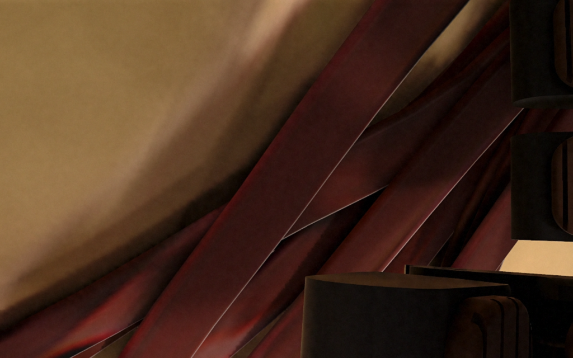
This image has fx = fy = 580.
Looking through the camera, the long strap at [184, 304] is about 12.6 centimetres away.
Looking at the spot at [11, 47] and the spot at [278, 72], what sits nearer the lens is the spot at [11, 47].
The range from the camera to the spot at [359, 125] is 11.9 centimetres.
